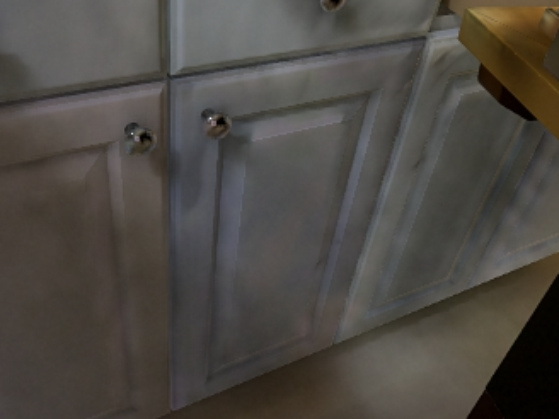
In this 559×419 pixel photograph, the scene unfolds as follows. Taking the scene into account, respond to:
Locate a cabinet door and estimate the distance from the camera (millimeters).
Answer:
(246, 297), 894 millimeters

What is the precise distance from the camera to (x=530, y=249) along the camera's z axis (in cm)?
133.5

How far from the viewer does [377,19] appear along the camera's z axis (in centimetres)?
68.3

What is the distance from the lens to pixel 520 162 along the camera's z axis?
1048 mm

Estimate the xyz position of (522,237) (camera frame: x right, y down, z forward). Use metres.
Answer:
(0.500, 0.059, 1.257)

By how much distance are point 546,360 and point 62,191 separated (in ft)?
1.61

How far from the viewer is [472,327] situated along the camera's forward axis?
1.35 meters

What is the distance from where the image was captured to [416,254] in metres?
1.07

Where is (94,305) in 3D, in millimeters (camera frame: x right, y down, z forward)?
(-221, 117, 745)

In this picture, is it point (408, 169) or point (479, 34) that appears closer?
point (479, 34)

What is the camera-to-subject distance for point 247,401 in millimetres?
1150

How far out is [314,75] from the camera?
68.9cm

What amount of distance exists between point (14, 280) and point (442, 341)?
0.93 metres

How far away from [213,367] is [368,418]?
1.161 ft

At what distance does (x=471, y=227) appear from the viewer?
44.07 inches

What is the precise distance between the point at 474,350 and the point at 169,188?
0.88 meters
